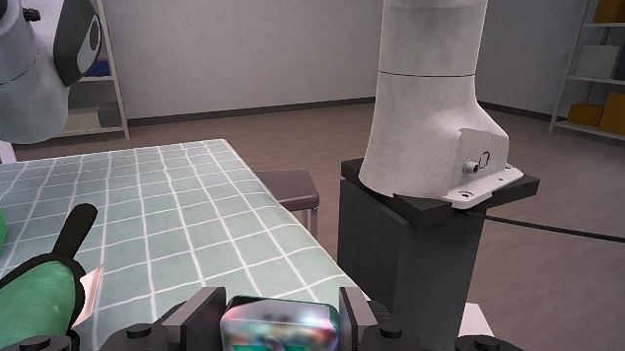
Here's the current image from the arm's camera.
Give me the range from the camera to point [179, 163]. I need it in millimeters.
561 millimeters
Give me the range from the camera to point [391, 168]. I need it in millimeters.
411 millimeters
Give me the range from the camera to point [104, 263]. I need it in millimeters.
320 millimeters
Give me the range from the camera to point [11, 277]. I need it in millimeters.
209 millimeters
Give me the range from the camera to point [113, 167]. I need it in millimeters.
543 millimeters
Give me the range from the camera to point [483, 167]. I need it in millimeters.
436 millimeters
